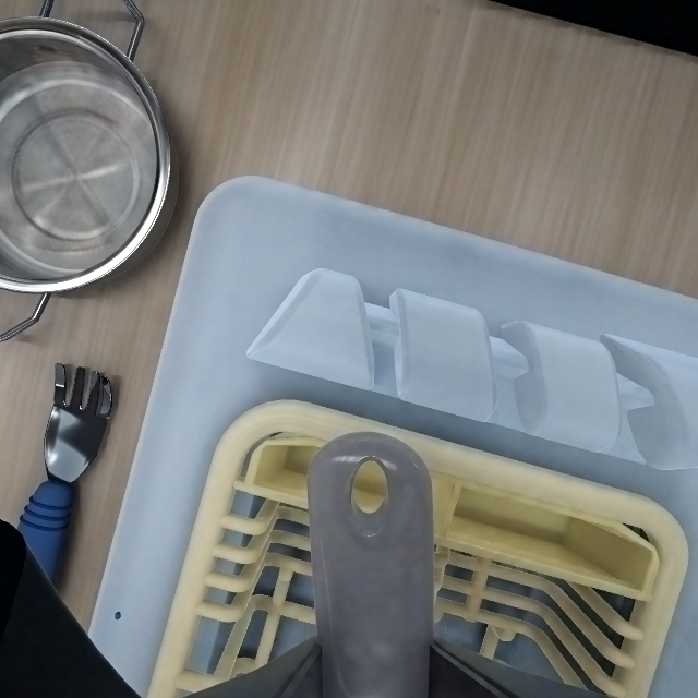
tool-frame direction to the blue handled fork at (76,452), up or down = down
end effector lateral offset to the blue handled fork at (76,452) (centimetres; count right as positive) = -12.1
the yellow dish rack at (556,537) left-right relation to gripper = right
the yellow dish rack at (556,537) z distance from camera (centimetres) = 18.4
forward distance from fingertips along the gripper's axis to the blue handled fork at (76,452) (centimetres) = 12.4
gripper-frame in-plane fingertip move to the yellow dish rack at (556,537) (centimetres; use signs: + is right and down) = 6.8, 3.2
